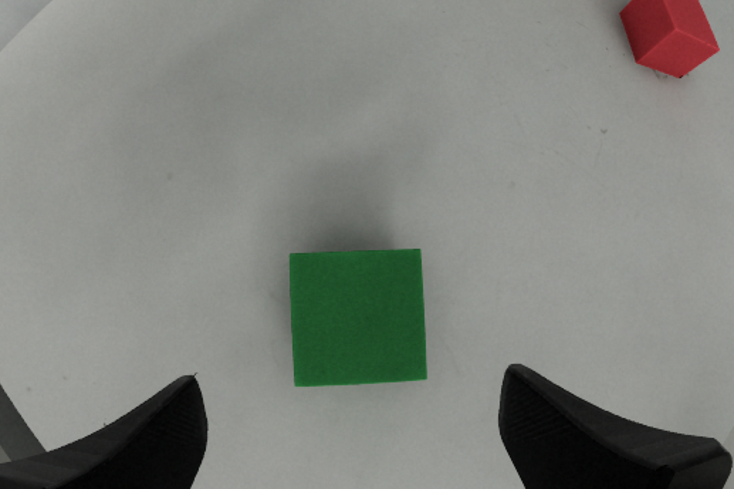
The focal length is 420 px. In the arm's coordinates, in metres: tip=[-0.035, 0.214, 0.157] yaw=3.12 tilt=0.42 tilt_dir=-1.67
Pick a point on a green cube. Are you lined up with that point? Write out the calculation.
Green cube: at (348, 344)
Where the gripper would land: (345, 372)
Offset right in the picture ≈ 0.001 m
Offset up in the picture ≈ 0.017 m
Picture right, in the arm's axes = (cos(yaw), sin(yaw)) = (cos(3.12), sin(3.12)) = (-1.000, 0.022)
Picture up, in the arm's axes = (-sin(yaw), cos(yaw)) = (-0.022, -1.000)
Move = offset right * picture right + offset up * picture up = 0.001 * (-1.000, 0.022) + 0.017 * (-0.022, -1.000) = (-0.001, -0.017) m
Target = tip + move = (-0.035, 0.214) + (-0.001, -0.017) = (-0.036, 0.197) m
Distance to move = sqrt((-0.001)^2 + (-0.017)^2) = 0.017 m
Lined up (within 0.02 m)? 0.017 < 0.02, so yes
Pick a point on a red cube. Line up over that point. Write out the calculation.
Red cube: at (669, 46)
Where the gripper would land: (345, 372)
Offset right in the picture ≈ 0.227 m
Offset up in the picture ≈ 0.201 m
Picture right, in the arm's axes = (cos(yaw), sin(yaw)) = (cos(3.12), sin(3.12)) = (-1.000, 0.022)
Picture up, in the arm's axes = (-sin(yaw), cos(yaw)) = (-0.022, -1.000)
Move = offset right * picture right + offset up * picture up = 0.227 * (-1.000, 0.022) + 0.201 * (-0.022, -1.000) = (-0.231, -0.196) m
Target = tip + move = (-0.035, 0.214) + (-0.231, -0.196) = (-0.266, 0.018) m
Distance to move = sqrt((-0.231)^2 + (-0.196)^2) = 0.303 m
Lined up before the move (within 0.02 m)? 0.303 >= 0.02, so no
